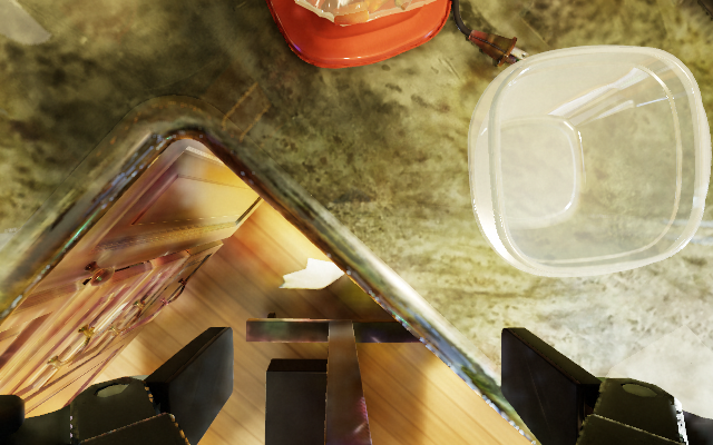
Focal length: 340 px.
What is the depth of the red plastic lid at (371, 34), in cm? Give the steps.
Physical size ≈ 13.6 cm
Edges: (282, 34), (436, 34)
Apparent size = 436 − 282 = 154 px
Distance from the camera = focal length × physical size / apparent size = 340 × 13.6 / 154 = 30.0 cm
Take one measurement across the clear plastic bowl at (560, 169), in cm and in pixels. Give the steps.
Physical size ≈ 15.4 cm
Edges: (589, 45), (589, 275)
Apparent size = 275 − 45 = 230 px
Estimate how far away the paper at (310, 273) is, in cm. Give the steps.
Physical size ≈ 11.2 cm
Edges: (310, 289), (311, 258)
Apparent size = √((311 − 310)² + (289 − 258)²) = 31 px
Distance from the camera = focal length × physical size / apparent size = 340 × 11.2 / 31 = 122.8 cm
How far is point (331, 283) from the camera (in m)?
1.24
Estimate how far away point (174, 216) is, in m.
0.56
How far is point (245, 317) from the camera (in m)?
1.23
